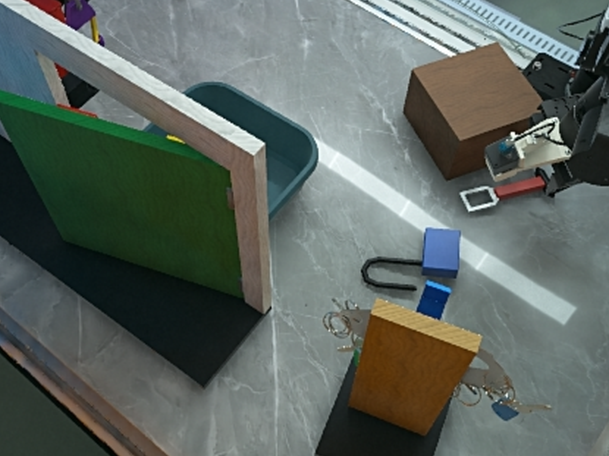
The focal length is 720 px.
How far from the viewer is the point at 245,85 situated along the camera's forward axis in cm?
107.0

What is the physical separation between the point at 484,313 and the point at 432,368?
0.278 meters

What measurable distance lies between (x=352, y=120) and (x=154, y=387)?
471 mm

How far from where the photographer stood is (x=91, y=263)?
2.927ft

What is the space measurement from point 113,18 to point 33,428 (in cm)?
92.4

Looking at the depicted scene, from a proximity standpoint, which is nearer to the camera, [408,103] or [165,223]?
[165,223]

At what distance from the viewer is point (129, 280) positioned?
0.880 m

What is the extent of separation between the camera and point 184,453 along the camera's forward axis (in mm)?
783

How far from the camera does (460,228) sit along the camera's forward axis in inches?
37.31

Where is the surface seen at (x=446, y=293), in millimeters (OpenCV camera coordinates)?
(122, 57, 620)

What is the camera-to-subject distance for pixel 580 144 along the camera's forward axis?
0.720 m

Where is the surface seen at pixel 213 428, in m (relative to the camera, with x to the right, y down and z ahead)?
(-0.103, 0.228, 0.799)

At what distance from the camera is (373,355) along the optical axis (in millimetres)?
654

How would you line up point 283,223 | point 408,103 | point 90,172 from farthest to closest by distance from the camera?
point 408,103
point 283,223
point 90,172

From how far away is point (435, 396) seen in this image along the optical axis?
67.7 cm

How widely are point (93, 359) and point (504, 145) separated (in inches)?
20.97
